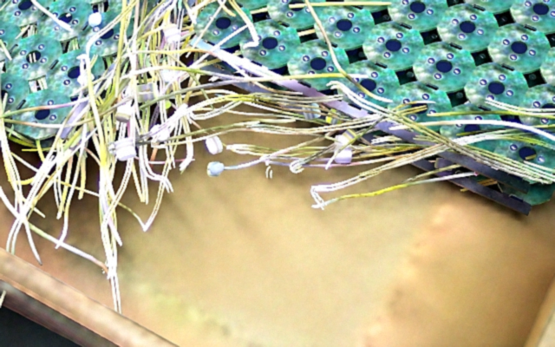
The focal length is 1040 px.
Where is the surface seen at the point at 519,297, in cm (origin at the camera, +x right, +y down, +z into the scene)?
(7.5, 3.8, 32.0)

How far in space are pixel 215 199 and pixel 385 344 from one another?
76 mm

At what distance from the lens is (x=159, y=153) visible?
35.9 cm

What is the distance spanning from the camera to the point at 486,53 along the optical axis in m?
0.357

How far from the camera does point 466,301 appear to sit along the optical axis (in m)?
0.321

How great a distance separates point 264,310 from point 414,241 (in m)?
0.053

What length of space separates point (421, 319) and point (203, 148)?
0.096 m

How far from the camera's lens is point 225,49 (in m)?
0.357

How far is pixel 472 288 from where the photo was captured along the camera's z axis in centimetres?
32.3

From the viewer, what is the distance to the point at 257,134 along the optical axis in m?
0.359

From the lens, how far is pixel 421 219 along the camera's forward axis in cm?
33.7

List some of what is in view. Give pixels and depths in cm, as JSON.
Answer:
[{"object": "circuit board panel", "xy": [104, 40], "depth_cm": 35.2}]

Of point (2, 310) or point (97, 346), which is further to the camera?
point (2, 310)

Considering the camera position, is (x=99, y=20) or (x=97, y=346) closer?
(x=97, y=346)

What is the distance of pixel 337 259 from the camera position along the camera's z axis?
33.3 cm

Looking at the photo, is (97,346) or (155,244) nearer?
(97,346)

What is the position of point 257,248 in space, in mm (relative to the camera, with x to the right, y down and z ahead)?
(-6, 24, 337)

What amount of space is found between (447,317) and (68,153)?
0.132 metres
